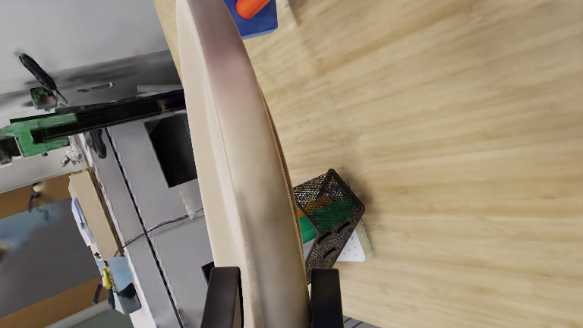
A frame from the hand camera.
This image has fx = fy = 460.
* **the black mesh organizer at (329, 256) depth estimate:** 0.49 meters
* **camera depth of the small white book at (363, 251):** 0.48 meters
* **the spot at pixel (398, 298) observed depth:** 0.48 meters
* **the spot at pixel (195, 137) distance to camera:** 0.25 meters
